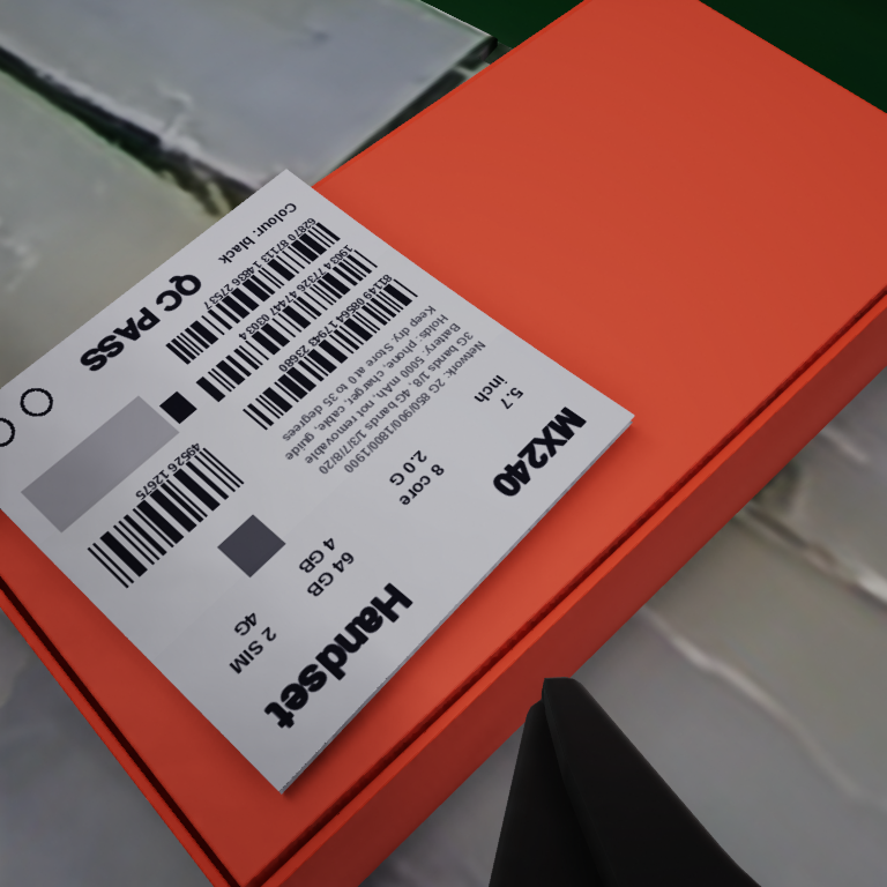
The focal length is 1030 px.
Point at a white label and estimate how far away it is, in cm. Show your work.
Position in the image: (314, 400)
Opposite edges: (111, 621), (435, 278)
Size in the image = sqrt((435 - 111)^2 + (621 - 278)^2) = 472 px
Actual size: about 7.6 cm
Distance from the camera = focal length * actual size / size in the image = 1030 * 7.6 / 472 = 16.6 cm
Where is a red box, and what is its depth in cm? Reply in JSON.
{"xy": [821, 393], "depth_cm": 18.7}
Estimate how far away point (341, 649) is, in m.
0.143
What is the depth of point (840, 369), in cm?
18.4
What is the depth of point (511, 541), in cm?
15.0
